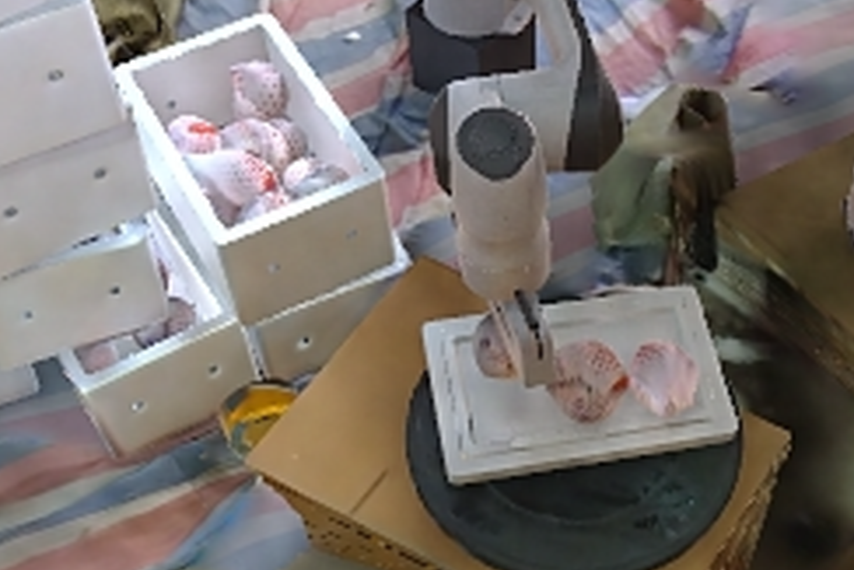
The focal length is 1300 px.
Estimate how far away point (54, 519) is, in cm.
164.1
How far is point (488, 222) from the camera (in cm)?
116.0
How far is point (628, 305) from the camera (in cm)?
155.9
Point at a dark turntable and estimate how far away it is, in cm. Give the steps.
Position in the image: (551, 529)
Edges: (413, 479), (737, 479)
Size in pixels = 737 - 413 = 324 px
Real size ≈ 36.4 cm
Distance from the camera = focal length · real size / size in pixels = 1300 · 36.4 / 324 = 146.0 cm
